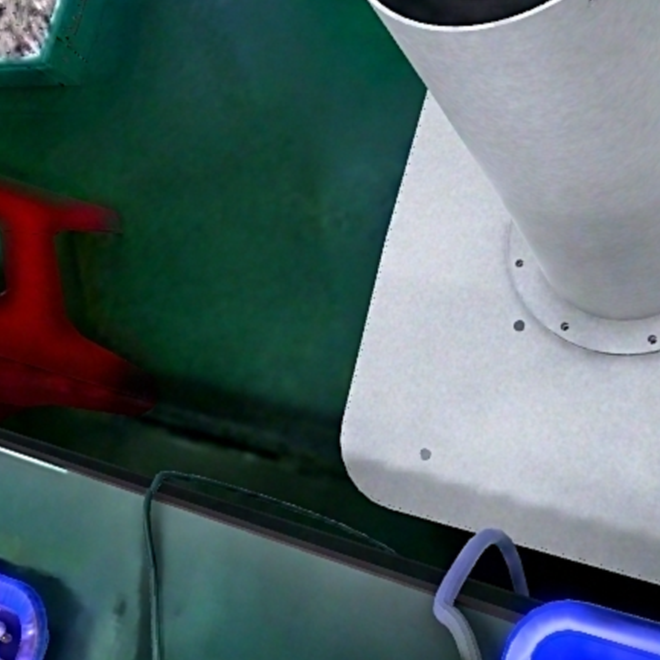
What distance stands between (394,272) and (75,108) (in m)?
1.131

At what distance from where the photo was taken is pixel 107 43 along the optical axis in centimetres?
176.0

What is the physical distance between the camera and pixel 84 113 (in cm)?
173.1

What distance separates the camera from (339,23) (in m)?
1.467

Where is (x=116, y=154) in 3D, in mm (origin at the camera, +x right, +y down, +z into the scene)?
(-441, -367, 1651)

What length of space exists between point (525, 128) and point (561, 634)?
0.272 m

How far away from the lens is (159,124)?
1617 millimetres

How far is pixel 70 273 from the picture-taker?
1.620 m

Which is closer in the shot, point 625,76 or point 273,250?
point 625,76

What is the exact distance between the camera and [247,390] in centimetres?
135.2

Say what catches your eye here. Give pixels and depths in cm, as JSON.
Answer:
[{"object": "green crate", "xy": [44, 72], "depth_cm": 173.2}]

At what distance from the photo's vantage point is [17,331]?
4.067 ft

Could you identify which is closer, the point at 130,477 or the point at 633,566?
the point at 130,477

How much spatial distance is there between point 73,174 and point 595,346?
127.4cm

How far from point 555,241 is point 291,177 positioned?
88.1cm

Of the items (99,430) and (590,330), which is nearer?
(590,330)

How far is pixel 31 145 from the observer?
5.853ft

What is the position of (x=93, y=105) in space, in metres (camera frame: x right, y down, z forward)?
(-0.511, -0.489, 1.724)
